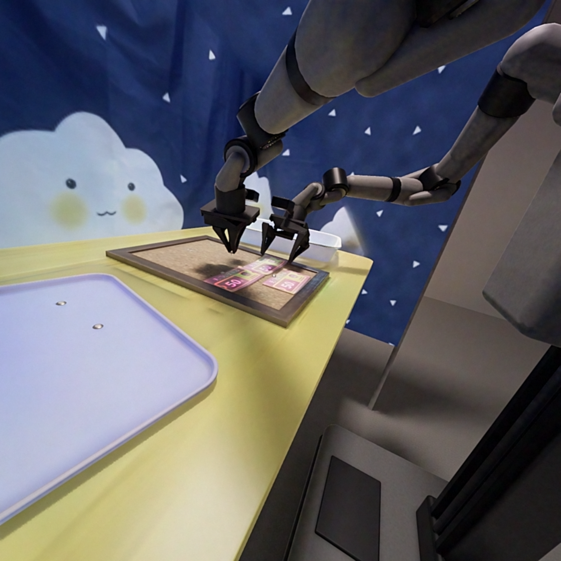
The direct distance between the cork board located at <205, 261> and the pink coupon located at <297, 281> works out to 8 inches.
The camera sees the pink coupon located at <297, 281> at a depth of 21 inches.
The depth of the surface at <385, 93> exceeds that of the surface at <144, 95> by 6 inches.
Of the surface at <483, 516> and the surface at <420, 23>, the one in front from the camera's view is the surface at <420, 23>.
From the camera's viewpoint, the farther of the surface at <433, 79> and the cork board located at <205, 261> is the surface at <433, 79>.
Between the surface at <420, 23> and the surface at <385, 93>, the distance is 32 inches.
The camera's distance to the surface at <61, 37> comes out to 18 inches.
